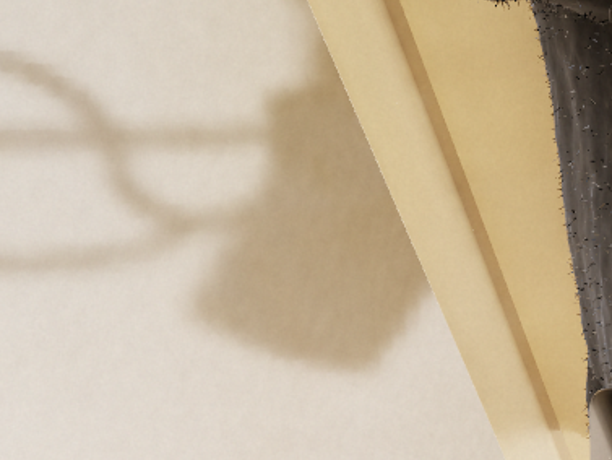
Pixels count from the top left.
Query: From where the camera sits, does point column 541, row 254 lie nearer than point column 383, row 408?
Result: Yes
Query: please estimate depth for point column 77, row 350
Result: Around 32.2cm
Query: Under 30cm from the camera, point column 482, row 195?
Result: Yes
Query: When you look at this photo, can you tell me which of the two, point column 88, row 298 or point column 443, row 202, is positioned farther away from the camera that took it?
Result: Point column 88, row 298
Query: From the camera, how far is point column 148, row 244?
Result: Around 33.6cm
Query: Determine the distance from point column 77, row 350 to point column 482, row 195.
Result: Around 12.7cm
